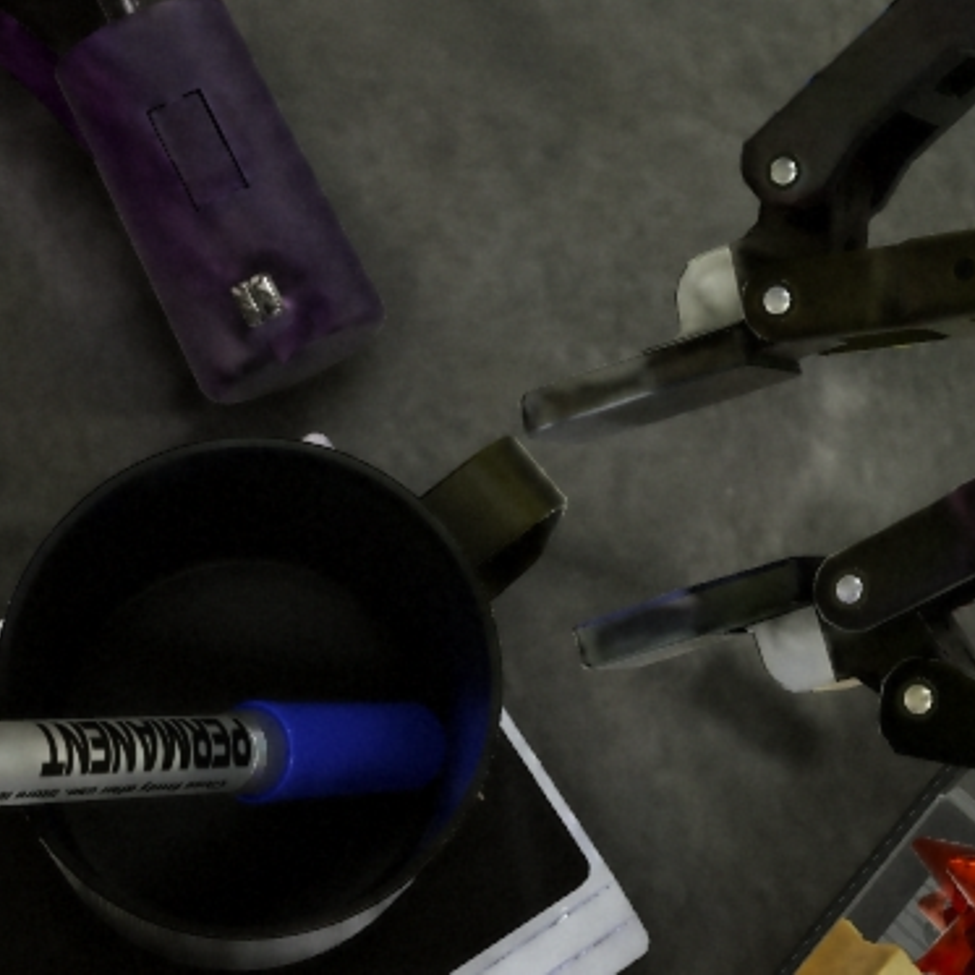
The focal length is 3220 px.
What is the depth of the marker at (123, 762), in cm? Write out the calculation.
Physical span ≈ 1.2 cm
Edge pixels: (122, 719), (125, 797)
Span in pixels = √((125 − 122)² + (797 − 719)²) = 78 px
Depth = focal length × physical span ÷ span in pixels = 3220 × 1.2 ÷ 78 = 49.5 cm
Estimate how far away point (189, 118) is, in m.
0.620
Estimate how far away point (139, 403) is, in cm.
64.4
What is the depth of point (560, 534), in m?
0.650
